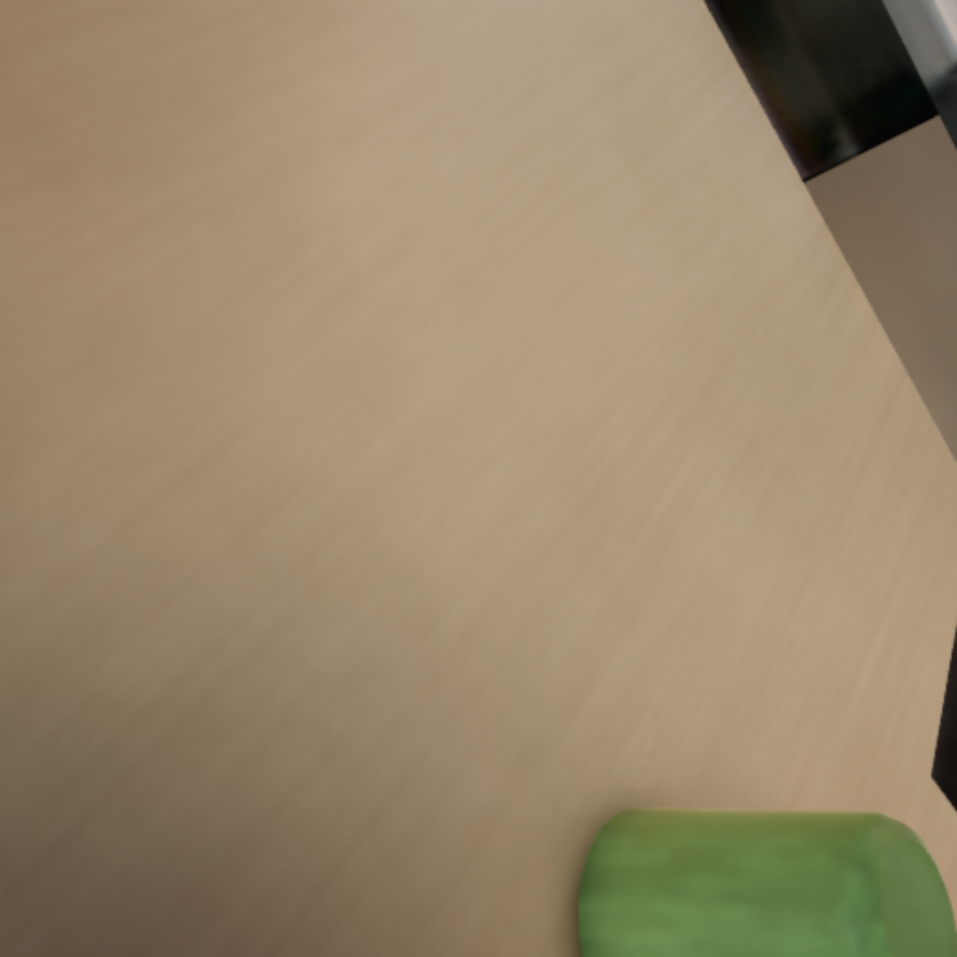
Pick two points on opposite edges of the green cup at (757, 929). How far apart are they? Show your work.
Physical span ~ 10.1 cm
Edges: (578, 929), (954, 929)
Apparent span = 954 - 578 = 376 px
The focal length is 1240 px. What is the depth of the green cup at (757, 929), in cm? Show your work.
Distance = focal length * physical span / apparent span = 1240 * 10.1 / 376 = 33.3 cm
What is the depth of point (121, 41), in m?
0.339
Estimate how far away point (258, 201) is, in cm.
35.8
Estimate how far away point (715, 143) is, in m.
0.580
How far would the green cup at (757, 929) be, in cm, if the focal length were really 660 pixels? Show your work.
Distance = focal length * physical span / apparent span = 660 * 10.1 / 376 = 17.7 cm
